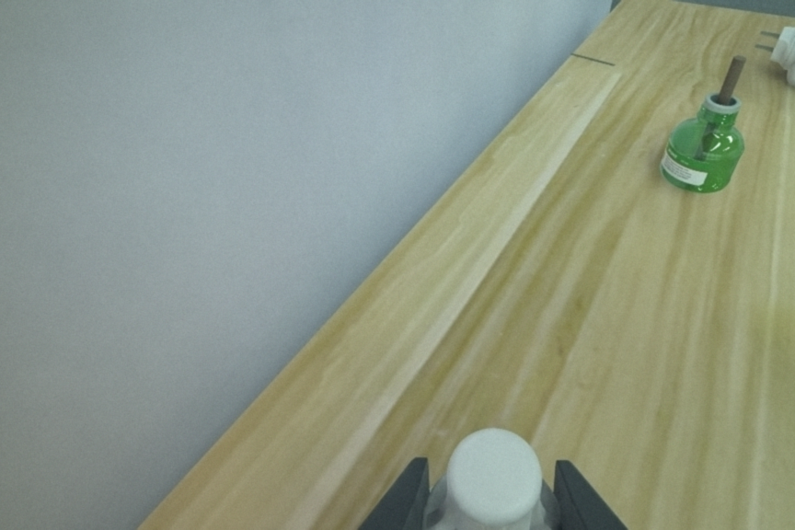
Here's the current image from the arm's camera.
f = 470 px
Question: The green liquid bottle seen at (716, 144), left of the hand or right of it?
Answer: right

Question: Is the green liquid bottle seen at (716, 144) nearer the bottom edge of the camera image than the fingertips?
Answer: no

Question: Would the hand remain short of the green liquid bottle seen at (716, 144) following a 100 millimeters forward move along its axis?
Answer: yes

